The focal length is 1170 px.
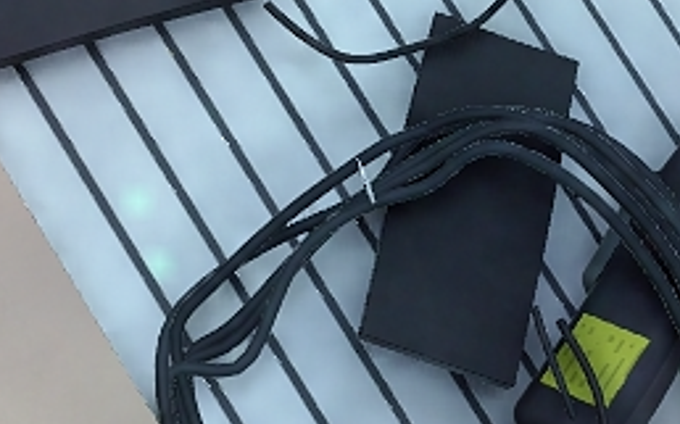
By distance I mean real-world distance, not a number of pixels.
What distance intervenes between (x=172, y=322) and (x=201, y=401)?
0.036 metres

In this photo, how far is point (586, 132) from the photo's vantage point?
1.507 feet

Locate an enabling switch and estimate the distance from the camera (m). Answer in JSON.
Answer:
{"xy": [541, 412], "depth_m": 0.458}

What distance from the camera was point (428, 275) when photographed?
47.5 cm

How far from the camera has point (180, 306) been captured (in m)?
0.456

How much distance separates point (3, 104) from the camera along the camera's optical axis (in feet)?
1.574

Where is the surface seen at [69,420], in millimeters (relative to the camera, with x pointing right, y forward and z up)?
(-72, 309, -56)

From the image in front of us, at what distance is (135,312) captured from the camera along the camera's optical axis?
47.0 centimetres

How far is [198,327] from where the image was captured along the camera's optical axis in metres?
0.473

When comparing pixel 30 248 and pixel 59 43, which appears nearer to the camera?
pixel 30 248

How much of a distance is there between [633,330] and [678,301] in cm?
2.1

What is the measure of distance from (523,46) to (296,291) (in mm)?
147

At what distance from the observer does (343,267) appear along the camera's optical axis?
49.2 cm

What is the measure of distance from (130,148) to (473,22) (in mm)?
156

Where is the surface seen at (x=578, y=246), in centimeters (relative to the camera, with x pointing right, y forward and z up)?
(10.5, 51.6, -1.5)

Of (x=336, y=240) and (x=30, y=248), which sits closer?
(x=30, y=248)

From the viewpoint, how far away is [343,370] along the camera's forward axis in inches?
18.94
